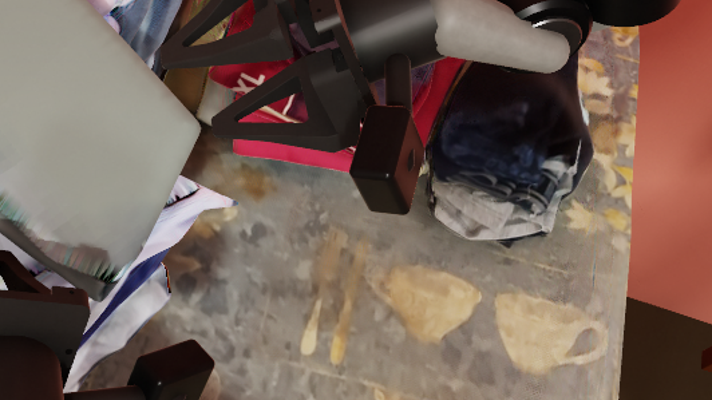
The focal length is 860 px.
| measured depth of the folded blue jeans at (x=137, y=11) | 65 centimetres |
| the folded grey shirt at (x=16, y=133) depth value | 51 centimetres |
| distance between the folded blue jeans at (x=137, y=11) and the folded grey shirt at (x=16, y=133) | 18 centimetres |
| the point at (x=372, y=312) depth estimate | 78 centimetres |
| which farther the point at (x=359, y=327) vs the point at (x=436, y=26) | The point at (x=359, y=327) |
| the point at (x=450, y=256) observed depth | 83 centimetres |
